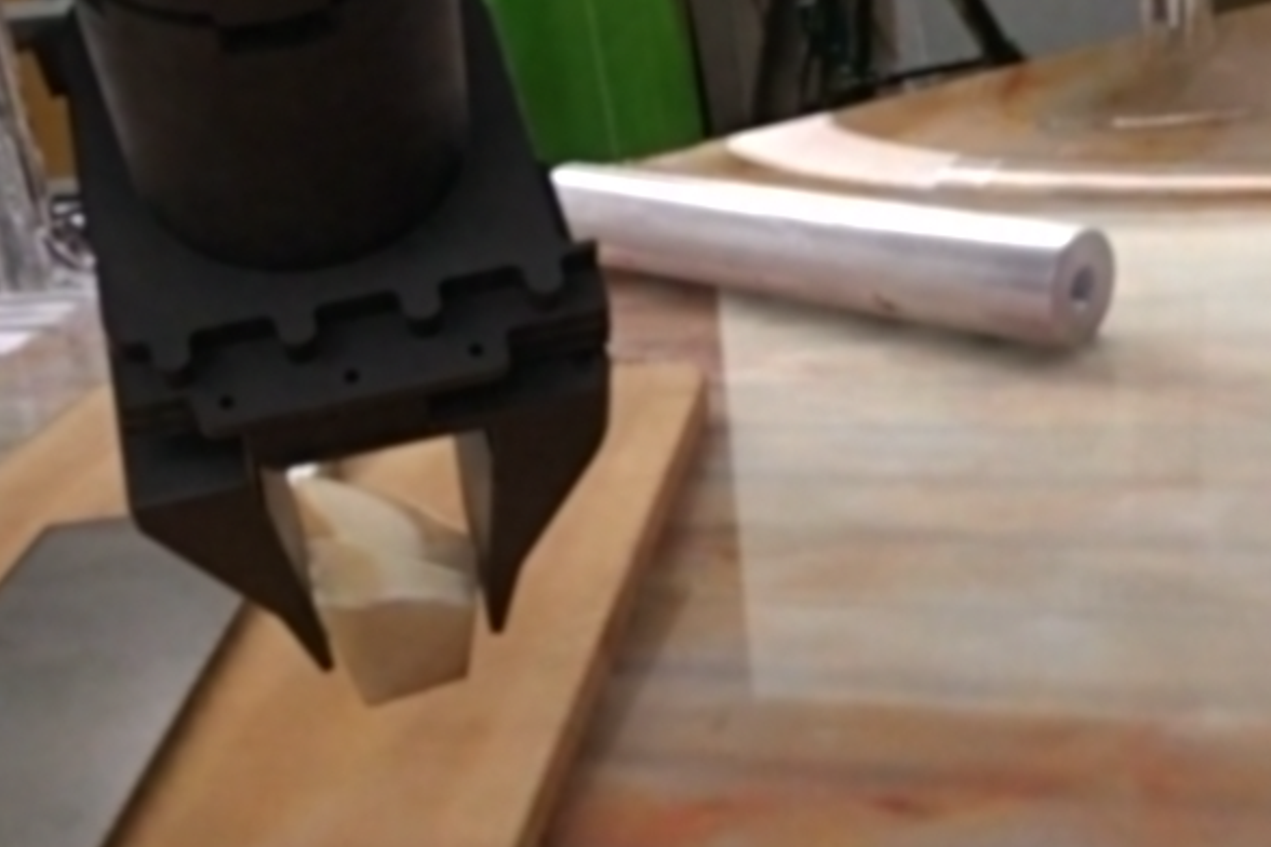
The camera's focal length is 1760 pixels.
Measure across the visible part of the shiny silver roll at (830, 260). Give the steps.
True size ~ 4.1 cm
Edges: (825, 304), (838, 196)
Size in the image = sqrt((838 - 825)**2 + (304 - 196)**2) = 109 px
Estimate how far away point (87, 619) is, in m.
0.474
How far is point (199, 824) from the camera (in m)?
0.384
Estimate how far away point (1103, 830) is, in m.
0.363
